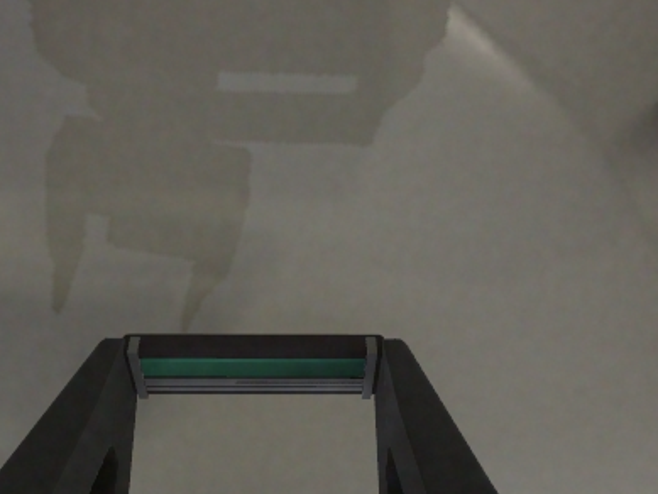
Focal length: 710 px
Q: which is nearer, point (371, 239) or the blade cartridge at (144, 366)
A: the blade cartridge at (144, 366)
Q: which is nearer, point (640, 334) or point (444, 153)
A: point (444, 153)
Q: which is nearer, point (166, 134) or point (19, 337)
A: point (166, 134)
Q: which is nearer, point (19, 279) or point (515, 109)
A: point (515, 109)
